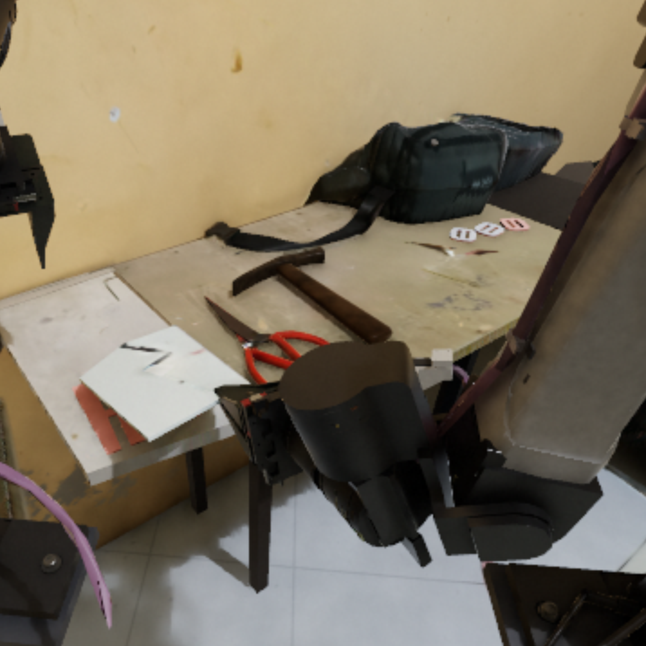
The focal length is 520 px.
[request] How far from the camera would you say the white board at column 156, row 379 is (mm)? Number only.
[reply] 490
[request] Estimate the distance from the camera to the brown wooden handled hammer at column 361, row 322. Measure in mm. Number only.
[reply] 654
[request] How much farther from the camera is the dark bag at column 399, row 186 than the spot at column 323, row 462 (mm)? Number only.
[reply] 603
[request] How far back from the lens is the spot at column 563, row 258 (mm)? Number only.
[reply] 241
